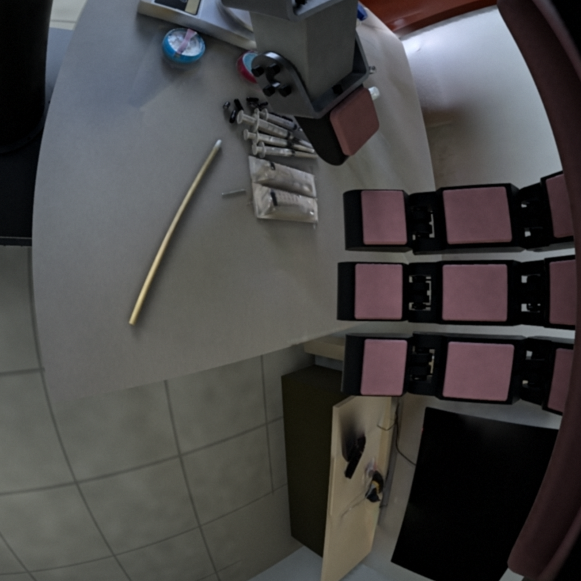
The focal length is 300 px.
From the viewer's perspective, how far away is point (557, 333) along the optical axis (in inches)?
26.70

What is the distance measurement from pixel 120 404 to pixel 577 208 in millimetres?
1136

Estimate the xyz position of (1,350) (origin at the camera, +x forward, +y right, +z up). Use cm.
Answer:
(59.5, -90.5, -19.2)

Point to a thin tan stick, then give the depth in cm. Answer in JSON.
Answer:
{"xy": [160, 252], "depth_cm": 26.2}

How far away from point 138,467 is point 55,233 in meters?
1.08

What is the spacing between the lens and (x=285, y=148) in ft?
1.22

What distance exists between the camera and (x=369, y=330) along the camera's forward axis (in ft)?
4.15

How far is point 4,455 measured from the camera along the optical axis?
547mm

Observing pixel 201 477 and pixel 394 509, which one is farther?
pixel 394 509

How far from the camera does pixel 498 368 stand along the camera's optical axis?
97 mm

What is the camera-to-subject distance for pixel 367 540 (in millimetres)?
1206

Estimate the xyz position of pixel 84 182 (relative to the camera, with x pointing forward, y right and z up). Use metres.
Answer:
(0.211, -0.188, 0.098)

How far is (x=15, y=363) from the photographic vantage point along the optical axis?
2.059 ft

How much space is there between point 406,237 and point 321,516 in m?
1.64

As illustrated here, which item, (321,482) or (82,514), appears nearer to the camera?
(82,514)

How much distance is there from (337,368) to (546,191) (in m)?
1.41

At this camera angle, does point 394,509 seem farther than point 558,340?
Yes

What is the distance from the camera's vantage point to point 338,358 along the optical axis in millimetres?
1306
